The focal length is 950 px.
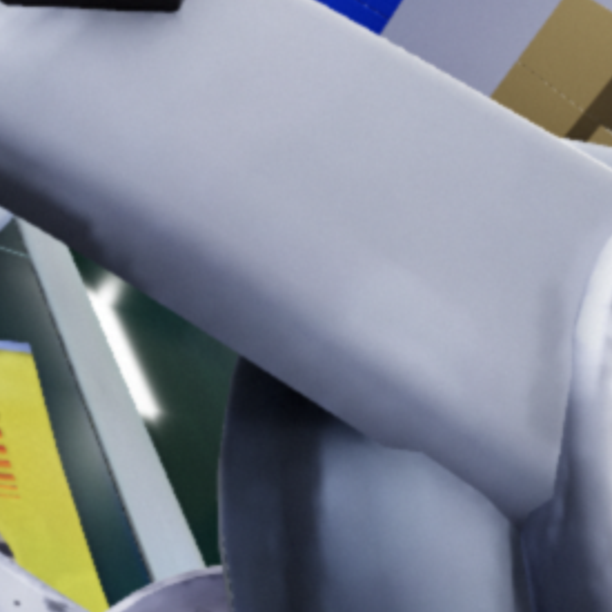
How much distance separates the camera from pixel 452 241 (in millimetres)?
76

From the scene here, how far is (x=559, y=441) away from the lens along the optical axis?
70 millimetres

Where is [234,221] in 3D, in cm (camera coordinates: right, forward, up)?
(-0.5, 7.1, 0.6)

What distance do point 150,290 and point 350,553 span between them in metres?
0.025

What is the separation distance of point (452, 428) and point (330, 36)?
3.6 cm

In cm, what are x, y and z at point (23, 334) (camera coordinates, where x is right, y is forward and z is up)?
(-17.9, 58.9, -1.7)

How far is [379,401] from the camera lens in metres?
0.070

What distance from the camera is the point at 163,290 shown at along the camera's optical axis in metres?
0.071

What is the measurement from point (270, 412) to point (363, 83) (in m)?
0.028

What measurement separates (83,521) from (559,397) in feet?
1.430

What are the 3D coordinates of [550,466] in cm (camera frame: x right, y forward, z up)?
(1.7, 6.9, -1.1)

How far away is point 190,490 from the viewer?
22.19 inches

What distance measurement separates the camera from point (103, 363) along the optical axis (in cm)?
61.6

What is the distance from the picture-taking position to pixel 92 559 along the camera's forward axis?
453 millimetres

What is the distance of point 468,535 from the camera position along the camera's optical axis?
69 millimetres

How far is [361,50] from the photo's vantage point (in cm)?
8.6
